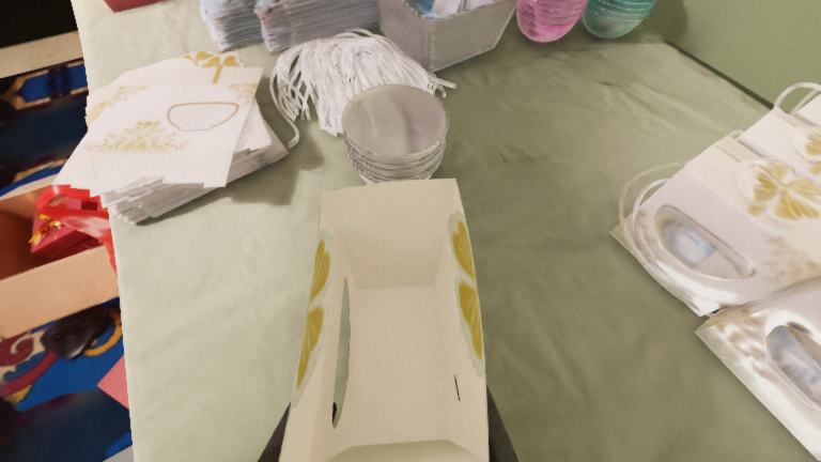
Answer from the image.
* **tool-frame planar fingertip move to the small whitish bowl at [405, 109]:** right 0.3 cm, then up 13.3 cm
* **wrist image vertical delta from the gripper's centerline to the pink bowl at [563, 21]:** up 24.3 cm
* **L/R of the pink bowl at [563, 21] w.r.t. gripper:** right
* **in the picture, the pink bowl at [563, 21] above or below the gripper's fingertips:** above
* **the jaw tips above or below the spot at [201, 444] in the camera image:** above
